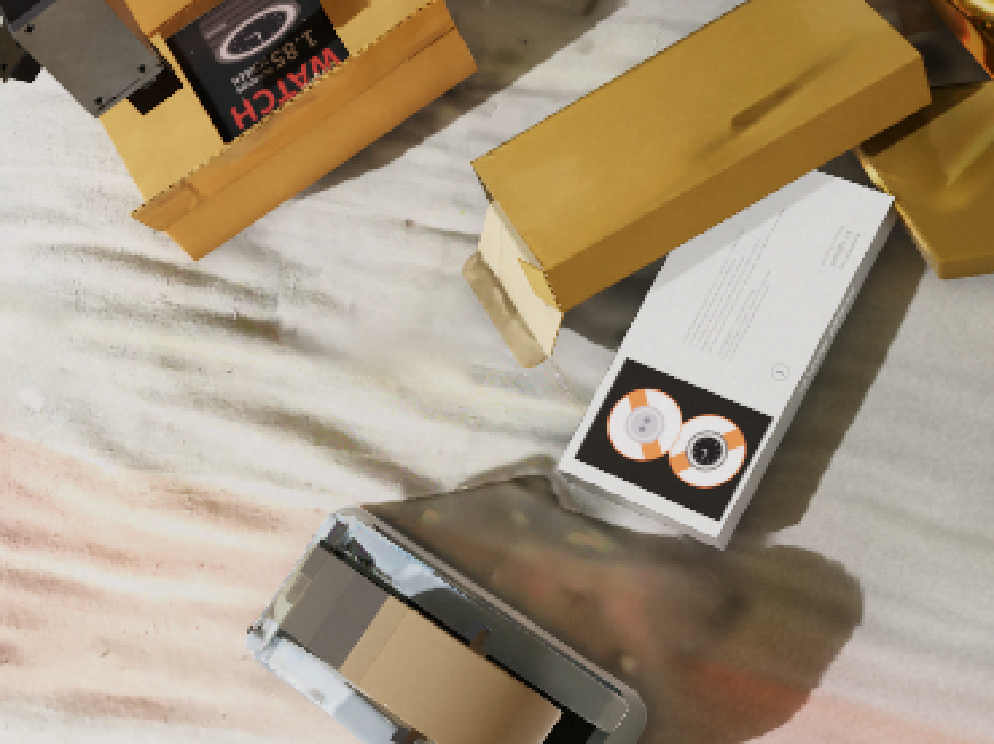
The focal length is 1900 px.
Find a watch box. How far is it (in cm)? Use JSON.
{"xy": [732, 398], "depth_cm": 98.8}
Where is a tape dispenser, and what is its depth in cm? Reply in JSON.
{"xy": [498, 707], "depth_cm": 90.4}
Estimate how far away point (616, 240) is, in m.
0.97
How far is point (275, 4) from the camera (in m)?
1.11
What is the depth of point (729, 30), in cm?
101.4
